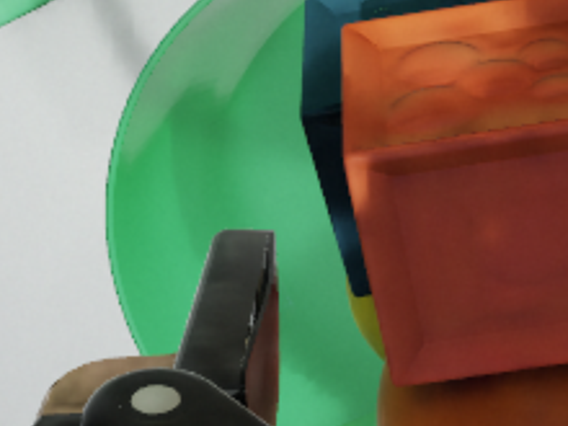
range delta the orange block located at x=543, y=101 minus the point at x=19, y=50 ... -154 millimeters
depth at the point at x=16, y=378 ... 454 millimeters
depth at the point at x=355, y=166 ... 238 millimeters
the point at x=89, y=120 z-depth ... 405 millimeters
